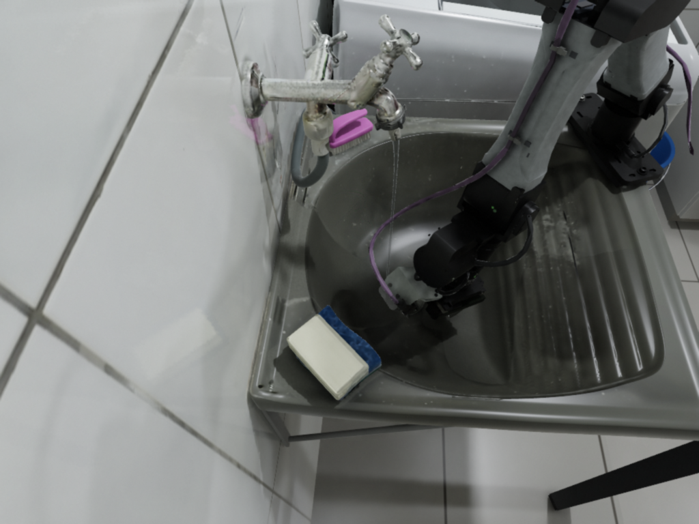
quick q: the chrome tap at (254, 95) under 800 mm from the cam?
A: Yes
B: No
A
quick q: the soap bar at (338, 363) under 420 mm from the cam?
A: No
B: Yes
A
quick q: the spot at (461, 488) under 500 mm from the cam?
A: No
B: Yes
A
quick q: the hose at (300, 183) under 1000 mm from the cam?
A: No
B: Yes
B
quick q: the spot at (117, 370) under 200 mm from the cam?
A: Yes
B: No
B
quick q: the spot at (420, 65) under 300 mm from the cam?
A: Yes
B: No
B
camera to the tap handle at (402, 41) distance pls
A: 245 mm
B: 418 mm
B
